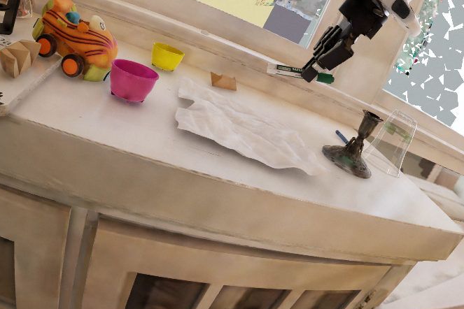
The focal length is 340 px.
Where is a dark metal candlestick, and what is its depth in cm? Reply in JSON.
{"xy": [346, 161], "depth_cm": 49.3}
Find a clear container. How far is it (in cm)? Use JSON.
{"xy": [389, 140], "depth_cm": 57.3}
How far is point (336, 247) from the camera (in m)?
0.38
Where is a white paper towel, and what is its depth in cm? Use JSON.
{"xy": [206, 113], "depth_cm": 40.7}
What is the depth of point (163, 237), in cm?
35.3
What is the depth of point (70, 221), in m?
0.33
